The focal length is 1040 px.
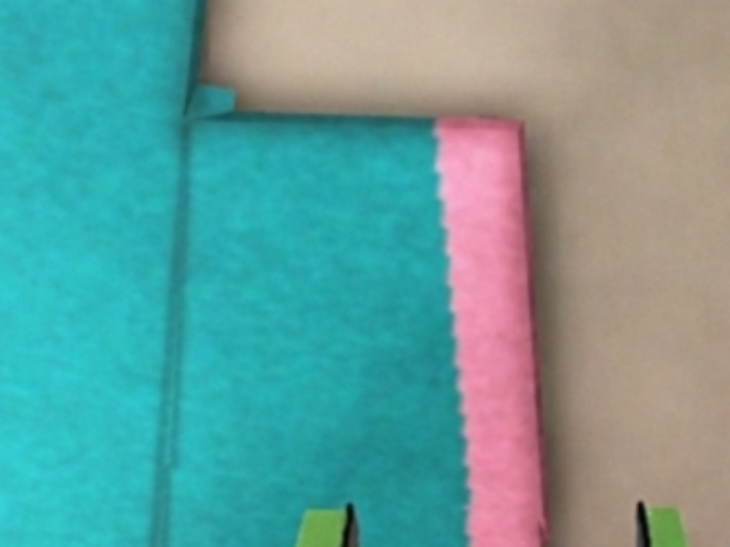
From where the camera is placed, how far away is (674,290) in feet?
0.580

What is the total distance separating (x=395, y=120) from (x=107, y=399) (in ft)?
0.236

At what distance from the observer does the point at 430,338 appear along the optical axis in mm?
180

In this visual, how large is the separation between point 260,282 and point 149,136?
0.098 ft

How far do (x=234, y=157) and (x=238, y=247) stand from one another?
0.015m

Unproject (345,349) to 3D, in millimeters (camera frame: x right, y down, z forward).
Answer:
(-3, 13, 182)

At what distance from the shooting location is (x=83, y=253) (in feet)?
0.593

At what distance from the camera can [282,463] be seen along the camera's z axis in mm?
192

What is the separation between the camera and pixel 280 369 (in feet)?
0.607

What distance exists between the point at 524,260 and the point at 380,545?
63 millimetres

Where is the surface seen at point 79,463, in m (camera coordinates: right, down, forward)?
(-0.051, 0.034, 0.197)

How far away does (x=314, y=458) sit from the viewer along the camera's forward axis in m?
0.191

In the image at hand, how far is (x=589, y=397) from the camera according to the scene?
0.612ft

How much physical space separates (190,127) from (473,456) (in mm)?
75

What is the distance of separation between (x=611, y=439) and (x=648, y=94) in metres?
0.065

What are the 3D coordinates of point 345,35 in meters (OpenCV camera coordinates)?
(-0.003, -0.038, 0.167)

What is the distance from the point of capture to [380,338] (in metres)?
0.181

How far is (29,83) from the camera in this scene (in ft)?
0.559
